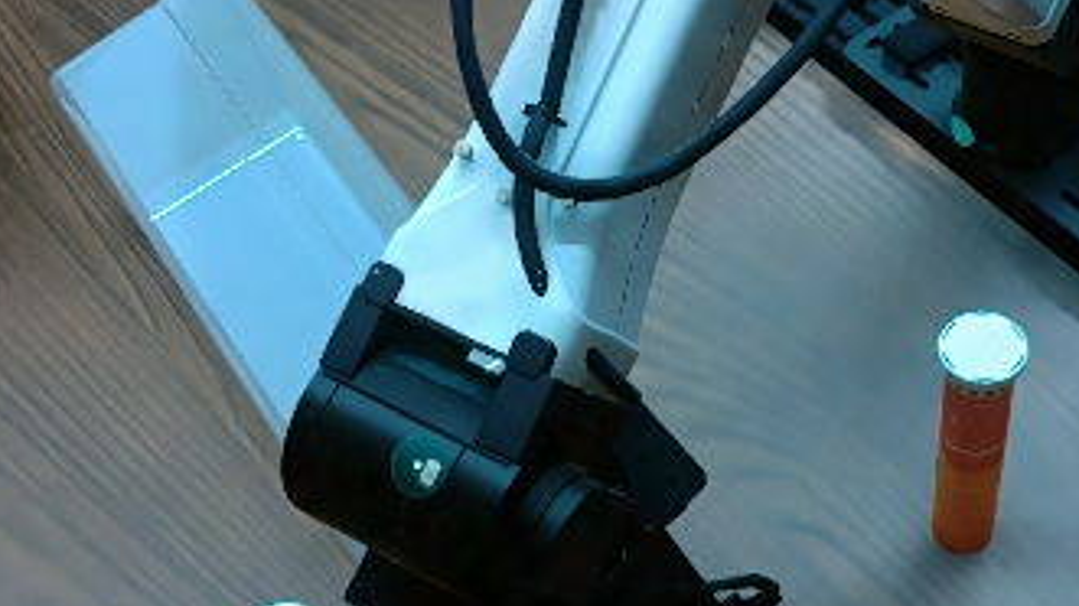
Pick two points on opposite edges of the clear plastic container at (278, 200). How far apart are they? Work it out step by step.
Actual size ≈ 10.1 cm
Edge pixels: (160, 260), (348, 119)
Size in the image = sqrt((348 - 160)^2 + (260 - 119)^2) = 235 px
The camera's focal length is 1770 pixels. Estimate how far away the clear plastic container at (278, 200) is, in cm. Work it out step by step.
Depth = focal length * actual size / size in the image = 1770 * 10.1 / 235 = 76.1 cm
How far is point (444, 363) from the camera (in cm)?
47.7
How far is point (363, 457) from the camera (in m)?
0.464
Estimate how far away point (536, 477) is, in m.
0.461
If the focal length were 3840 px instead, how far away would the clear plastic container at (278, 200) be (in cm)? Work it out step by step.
Depth = focal length * actual size / size in the image = 3840 * 10.1 / 235 = 165.0 cm
